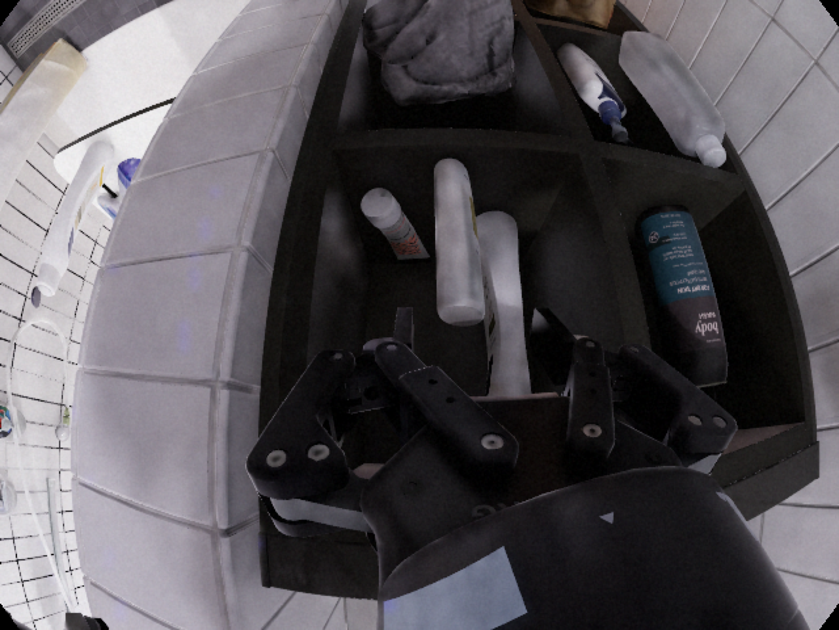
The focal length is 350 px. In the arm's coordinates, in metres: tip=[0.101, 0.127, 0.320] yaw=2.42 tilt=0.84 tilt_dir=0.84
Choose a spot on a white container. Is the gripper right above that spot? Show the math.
White container: pixel (462, 269)
Spot straight below the gripper: (440, 16)
Gap right in the image ~ 0.001 m
Gap up in the image ~ -0.027 m
Image right, in the arm's axes = (cos(yaw), sin(yaw)) = (cos(2.42), sin(2.42)) = (-0.751, 0.661)
Image up, in the arm's axes = (-sin(yaw), cos(yaw)) = (-0.661, -0.751)
Move = gap right * image right + gap up * image up = 0.001 * (-0.751, 0.661) + (-0.027) * (-0.661, -0.751) = (0.017, 0.021) m
New position = tip + move = (0.101, 0.127) + (0.017, 0.021) = (0.118, 0.148) m
Length of the move = sqrt(0.017**2 + 0.021**2) = 0.027 m
Lined up (within 0.02 m)? 0.027 >= 0.02, so no
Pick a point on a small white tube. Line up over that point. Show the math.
Small white tube: pixel (407, 246)
Spot straight below the gripper: (440, 16)
Gap right in the image ~ -0.035 m
Gap up in the image ~ -0.133 m
Image right, in the arm's axes = (cos(yaw), sin(yaw)) = (cos(2.42), sin(2.42)) = (-0.751, 0.661)
Image up, in the arm's axes = (-sin(yaw), cos(yaw)) = (-0.661, -0.751)
Move = gap right * image right + gap up * image up = -0.035 * (-0.751, 0.661) + (-0.133) * (-0.661, -0.751) = (0.114, 0.077) m
New position = tip + move = (0.101, 0.127) + (0.114, 0.077) = (0.215, 0.204) m
Length of the move = sqrt(0.114**2 + 0.077**2) = 0.138 m
Lined up already (within 0.02 m)? 0.138 >= 0.02, so no
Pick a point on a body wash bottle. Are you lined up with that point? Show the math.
Body wash bottle: pixel (669, 243)
Spot straight below the gripper: (440, 16)
Gap right in the image ~ 0.206 m
Gap up in the image ~ -0.059 m
Image right, in the arm's axes = (cos(yaw), sin(yaw)) = (cos(2.42), sin(2.42)) = (-0.751, 0.661)
Image up, in the arm's axes = (-sin(yaw), cos(yaw)) = (-0.661, -0.751)
Move = gap right * image right + gap up * image up = 0.206 * (-0.751, 0.661) + (-0.059) * (-0.661, -0.751) = (-0.116, 0.180) m
New position = tip + move = (0.101, 0.127) + (-0.116, 0.180) = (-0.015, 0.307) m
Length of the move = sqrt((-0.116)**2 + 0.180**2) = 0.214 m
Lined up (within 0.02 m)? 0.214 >= 0.02, so no
